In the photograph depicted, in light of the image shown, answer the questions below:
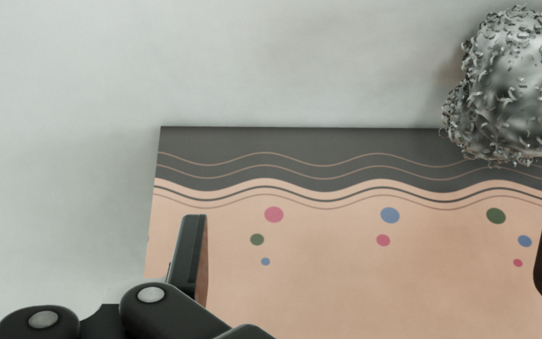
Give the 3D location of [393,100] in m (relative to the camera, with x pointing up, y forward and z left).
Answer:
(0.030, 0.270, -0.054)

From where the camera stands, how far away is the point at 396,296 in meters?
0.235

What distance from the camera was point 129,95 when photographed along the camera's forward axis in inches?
10.41

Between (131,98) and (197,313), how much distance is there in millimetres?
176

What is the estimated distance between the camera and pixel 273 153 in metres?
0.273

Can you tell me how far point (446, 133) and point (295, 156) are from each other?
7.2 cm

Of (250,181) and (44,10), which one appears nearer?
(44,10)

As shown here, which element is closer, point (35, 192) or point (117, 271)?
point (35, 192)

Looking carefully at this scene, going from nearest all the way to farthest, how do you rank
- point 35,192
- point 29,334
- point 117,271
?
1. point 29,334
2. point 35,192
3. point 117,271

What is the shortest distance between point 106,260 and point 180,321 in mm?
301

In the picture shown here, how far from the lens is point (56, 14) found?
228mm

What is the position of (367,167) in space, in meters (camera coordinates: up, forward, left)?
(0.001, 0.271, -0.043)

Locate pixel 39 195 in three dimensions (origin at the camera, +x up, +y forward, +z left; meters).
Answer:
(-0.014, 0.327, 0.125)

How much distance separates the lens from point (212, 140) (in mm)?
277

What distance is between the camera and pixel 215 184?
0.861 ft

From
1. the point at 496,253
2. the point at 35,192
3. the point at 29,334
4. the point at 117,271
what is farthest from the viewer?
the point at 117,271

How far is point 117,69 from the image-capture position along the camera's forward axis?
0.252 m

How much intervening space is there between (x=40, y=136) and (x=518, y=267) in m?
0.219

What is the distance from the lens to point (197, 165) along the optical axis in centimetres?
26.8

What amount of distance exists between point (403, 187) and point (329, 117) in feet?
0.152

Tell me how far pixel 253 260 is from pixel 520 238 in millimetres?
110

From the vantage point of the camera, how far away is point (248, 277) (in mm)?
237

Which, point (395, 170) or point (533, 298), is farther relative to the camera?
point (395, 170)
